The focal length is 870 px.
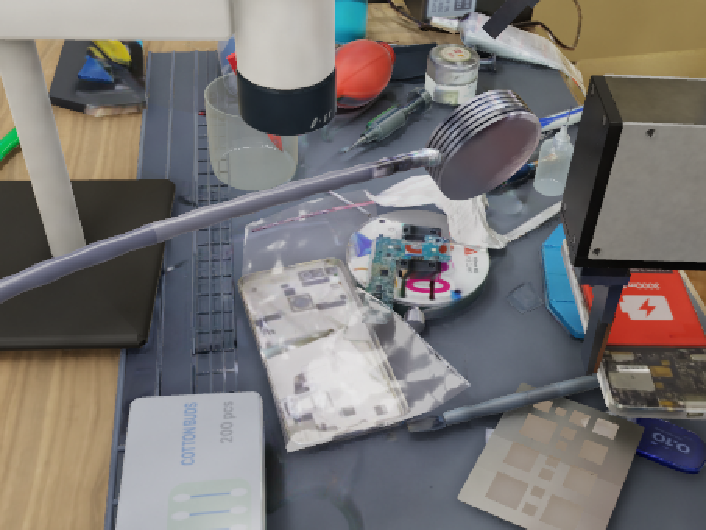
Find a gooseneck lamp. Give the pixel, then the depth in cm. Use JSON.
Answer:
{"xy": [499, 137], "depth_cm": 45.7}

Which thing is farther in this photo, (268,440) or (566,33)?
(566,33)

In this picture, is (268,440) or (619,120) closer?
(619,120)

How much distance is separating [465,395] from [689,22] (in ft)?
5.839

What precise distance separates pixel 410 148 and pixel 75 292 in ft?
1.042

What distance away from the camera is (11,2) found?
49.2 centimetres

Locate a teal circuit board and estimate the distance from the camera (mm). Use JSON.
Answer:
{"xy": [385, 261], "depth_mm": 624}

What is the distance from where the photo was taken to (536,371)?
1.895 feet

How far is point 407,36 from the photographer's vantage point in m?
0.937

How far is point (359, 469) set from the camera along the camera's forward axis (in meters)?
0.516

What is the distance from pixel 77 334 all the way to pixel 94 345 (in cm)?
1.3

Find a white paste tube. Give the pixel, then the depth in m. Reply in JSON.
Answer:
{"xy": [508, 44], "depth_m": 0.890}

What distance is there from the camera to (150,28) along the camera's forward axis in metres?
0.505

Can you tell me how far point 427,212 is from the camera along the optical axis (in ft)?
2.221

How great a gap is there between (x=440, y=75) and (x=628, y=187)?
1.448 feet

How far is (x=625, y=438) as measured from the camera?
52.9 cm

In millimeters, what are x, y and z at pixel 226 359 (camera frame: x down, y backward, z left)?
(62, -579, 83)

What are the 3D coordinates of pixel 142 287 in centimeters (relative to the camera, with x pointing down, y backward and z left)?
(1.6, -60.7, 14.4)

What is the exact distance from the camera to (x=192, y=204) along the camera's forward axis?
2.304 ft

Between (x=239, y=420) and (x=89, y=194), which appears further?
(x=89, y=194)

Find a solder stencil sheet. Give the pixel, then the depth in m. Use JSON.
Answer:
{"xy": [572, 437], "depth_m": 0.530}
